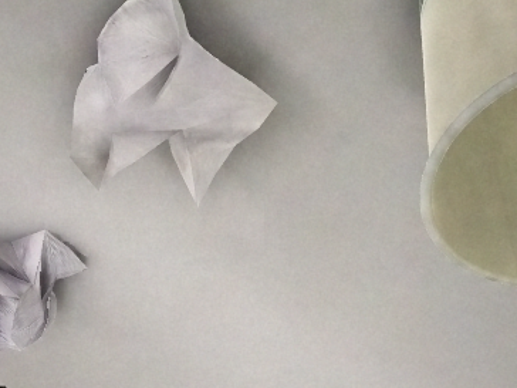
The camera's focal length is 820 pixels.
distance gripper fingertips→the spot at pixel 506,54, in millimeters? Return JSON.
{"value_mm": 109}
